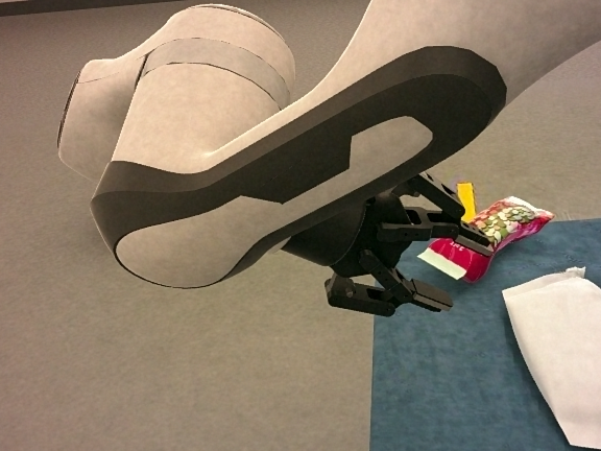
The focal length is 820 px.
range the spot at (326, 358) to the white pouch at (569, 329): 1.23 metres.
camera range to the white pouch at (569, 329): 0.77 metres.
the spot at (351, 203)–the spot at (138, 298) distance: 1.94 metres.
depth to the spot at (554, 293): 0.82 metres.
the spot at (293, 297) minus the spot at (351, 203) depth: 1.78 metres.
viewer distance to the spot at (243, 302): 2.21 metres.
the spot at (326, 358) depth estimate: 1.97 metres.
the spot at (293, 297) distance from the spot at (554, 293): 1.41 metres.
